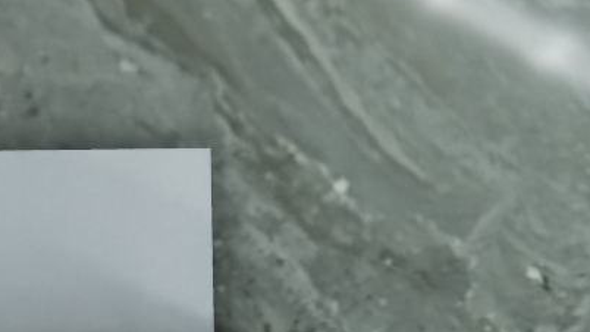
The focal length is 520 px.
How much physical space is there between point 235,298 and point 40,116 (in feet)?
0.20

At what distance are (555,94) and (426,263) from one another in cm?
4.8

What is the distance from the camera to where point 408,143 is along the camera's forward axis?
0.12 meters

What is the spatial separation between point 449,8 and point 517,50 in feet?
0.06

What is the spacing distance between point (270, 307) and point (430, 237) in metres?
0.04

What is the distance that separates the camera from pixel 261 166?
12.0 cm

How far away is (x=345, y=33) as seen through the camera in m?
0.12

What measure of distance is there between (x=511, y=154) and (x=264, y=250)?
6.0cm

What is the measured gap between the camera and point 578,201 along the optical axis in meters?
0.13

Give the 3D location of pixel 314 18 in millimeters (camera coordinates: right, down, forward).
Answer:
(4, -33, 118)

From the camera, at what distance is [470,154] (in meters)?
0.12

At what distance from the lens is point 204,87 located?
0.384 ft

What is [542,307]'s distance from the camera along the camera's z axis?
12.8 centimetres

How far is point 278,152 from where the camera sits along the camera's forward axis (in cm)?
12.0

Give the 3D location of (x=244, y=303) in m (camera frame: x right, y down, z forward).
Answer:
(-0.012, 0.032, 0.122)

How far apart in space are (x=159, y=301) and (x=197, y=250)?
14 mm

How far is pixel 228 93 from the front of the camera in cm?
11.8

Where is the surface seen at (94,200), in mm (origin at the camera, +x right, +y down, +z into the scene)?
(-44, 8, 112)
